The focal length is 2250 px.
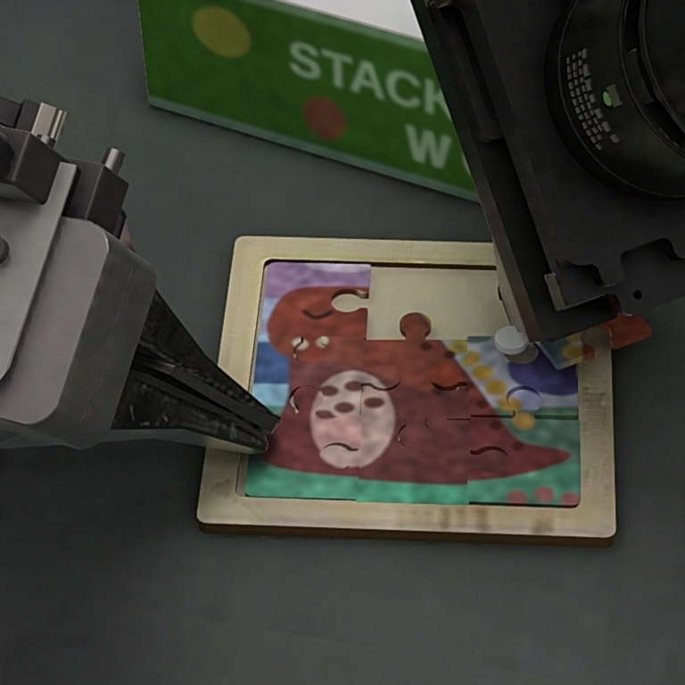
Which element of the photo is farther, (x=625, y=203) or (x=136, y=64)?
(x=136, y=64)

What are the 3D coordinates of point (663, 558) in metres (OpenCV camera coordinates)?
(0.083, 0.056, 0.580)

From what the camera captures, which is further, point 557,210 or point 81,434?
point 557,210

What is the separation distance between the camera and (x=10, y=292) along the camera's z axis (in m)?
0.436

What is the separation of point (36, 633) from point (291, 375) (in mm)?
105

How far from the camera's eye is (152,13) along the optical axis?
0.680 metres

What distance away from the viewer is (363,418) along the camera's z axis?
0.608 m

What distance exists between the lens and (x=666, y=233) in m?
0.530

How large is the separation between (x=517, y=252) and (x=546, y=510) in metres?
0.078

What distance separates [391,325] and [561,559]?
0.305 feet

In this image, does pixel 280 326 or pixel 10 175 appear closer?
pixel 10 175

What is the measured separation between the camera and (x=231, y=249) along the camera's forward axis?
0.663m

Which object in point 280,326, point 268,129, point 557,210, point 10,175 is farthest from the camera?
point 268,129

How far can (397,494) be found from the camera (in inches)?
23.21

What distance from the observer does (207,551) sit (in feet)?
1.917

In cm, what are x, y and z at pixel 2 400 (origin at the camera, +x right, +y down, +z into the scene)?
(-6.6, 1.1, 43.4)

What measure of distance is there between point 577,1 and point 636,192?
4.6cm

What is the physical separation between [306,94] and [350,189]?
0.104 feet

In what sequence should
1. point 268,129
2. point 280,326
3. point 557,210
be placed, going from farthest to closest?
point 268,129 > point 280,326 > point 557,210

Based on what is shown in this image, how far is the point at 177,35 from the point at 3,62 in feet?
0.245

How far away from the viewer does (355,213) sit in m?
0.673

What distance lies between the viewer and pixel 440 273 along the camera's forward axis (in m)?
0.650

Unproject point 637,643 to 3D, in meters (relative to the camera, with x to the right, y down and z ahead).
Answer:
(0.074, 0.075, 0.561)
